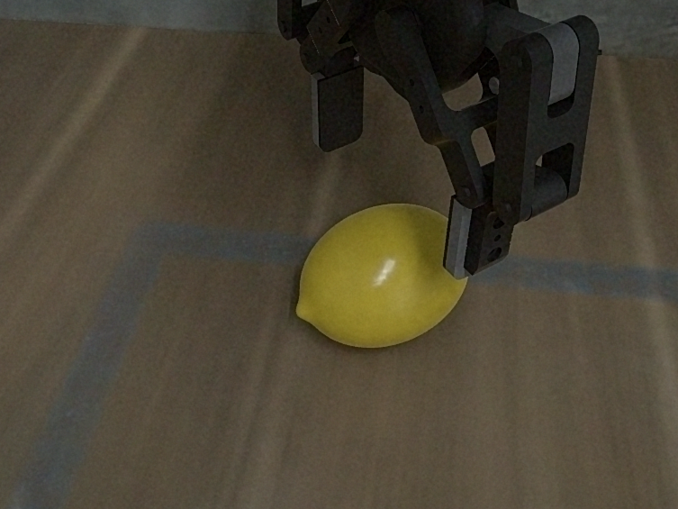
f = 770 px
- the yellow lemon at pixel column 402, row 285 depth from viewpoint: 32.5 cm
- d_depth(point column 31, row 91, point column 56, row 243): 10.4 cm
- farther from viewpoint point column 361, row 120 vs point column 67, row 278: point column 67, row 278
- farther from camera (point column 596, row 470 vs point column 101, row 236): point column 101, row 236
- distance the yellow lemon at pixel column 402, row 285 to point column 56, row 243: 20.2 cm
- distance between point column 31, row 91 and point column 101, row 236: 16.4 cm
